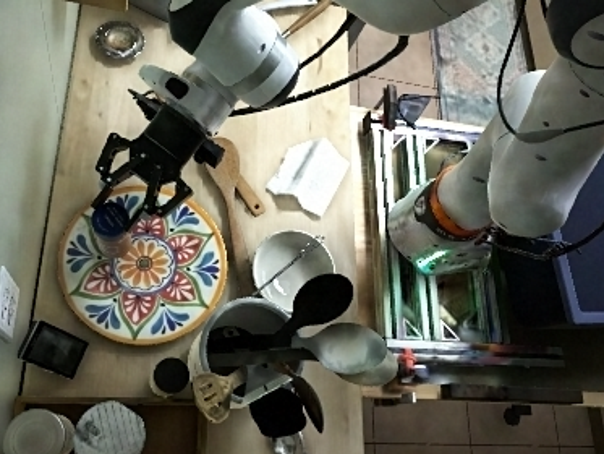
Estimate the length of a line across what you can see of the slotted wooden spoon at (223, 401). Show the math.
True span ≈ 5.5 cm
Endpoints: (219, 376), (226, 418)
Span in pixels = √((226 - 219)² + (418 - 376)²) = 43 px
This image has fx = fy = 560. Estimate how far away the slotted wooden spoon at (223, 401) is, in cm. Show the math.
Distance = focal length × true span / span in pixels = 560 × 5.5 / 43 = 71.6 cm
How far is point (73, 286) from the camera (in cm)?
86.2
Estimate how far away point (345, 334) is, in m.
0.731
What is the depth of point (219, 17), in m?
0.631
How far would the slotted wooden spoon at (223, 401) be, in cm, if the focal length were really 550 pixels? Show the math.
Distance = focal length × true span / span in pixels = 550 × 5.5 / 43 = 70.3 cm
